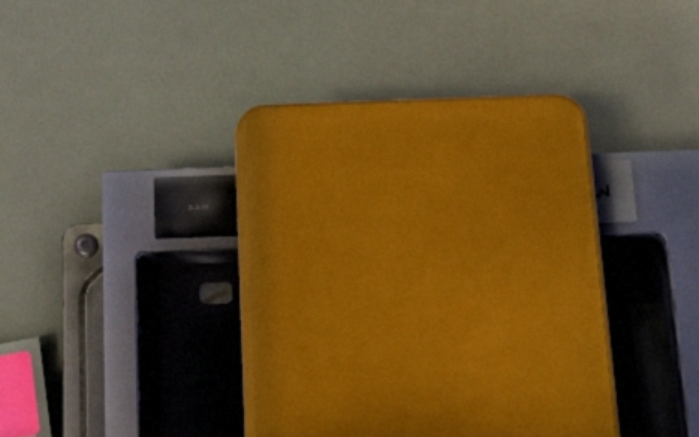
What's the distance to the spot at (544, 428) from the camera position in meters?
Answer: 0.259 m
closer one? the spot at (686, 409) / the spot at (668, 56)
Answer: the spot at (686, 409)
Range to the spot at (466, 6) in meters?
Answer: 0.337 m
What's the range from the camera to the spot at (250, 166) in meters?
Answer: 0.270 m
What's the camera depth reading for the spot at (198, 436) in meters?
Answer: 0.279 m
Please estimate how far the spot at (250, 166) lies from the spot at (198, 436). In meters, please.
Answer: 0.057 m
What is the depth value of the spot at (527, 139) in meters?
Answer: 0.276 m
